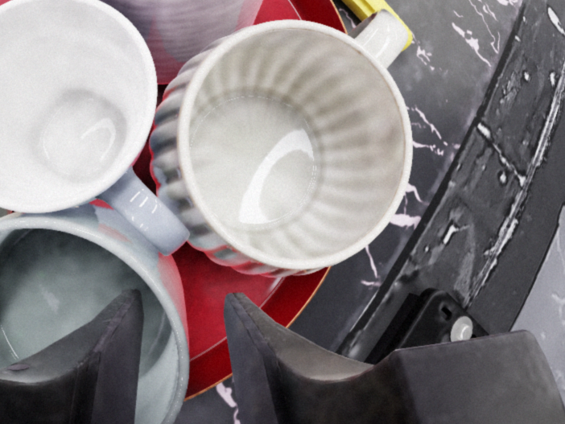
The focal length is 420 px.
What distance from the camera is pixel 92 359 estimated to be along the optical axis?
7.8cm

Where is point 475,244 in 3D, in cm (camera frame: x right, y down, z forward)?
(13.5, 2.0, 27.6)

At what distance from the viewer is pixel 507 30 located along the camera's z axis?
0.284 m

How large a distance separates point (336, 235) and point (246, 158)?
58 mm

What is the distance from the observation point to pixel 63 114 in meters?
0.179

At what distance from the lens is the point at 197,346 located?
20.8 centimetres

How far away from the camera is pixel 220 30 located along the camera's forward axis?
6.10 inches

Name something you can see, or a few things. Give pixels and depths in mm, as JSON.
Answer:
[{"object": "small cup", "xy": [60, 88], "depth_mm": 173}, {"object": "grey white ribbed cup", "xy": [291, 174], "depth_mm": 215}]

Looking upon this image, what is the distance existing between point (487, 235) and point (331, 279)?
12.9cm

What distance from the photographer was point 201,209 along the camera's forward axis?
13.0 cm

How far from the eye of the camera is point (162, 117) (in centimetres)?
14.6

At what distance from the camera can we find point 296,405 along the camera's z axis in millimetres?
70

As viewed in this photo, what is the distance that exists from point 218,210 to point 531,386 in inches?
6.94

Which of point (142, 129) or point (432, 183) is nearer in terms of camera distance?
point (142, 129)

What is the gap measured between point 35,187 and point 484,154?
27.5 centimetres

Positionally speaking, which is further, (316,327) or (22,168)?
(316,327)

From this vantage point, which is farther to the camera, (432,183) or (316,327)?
(432,183)

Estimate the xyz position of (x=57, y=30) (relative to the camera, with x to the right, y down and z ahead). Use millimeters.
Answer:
(-76, -67, 126)
